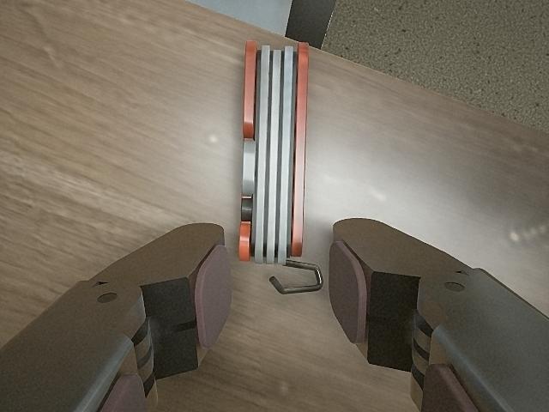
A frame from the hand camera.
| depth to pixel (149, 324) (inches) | 4.5 |
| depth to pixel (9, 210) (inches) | 8.2 |
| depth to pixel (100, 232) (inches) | 8.2 |
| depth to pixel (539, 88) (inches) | 44.6 |
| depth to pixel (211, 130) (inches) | 8.2 |
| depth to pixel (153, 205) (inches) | 8.2 |
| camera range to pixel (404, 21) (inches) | 44.6 |
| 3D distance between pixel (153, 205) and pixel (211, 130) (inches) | 1.9 |
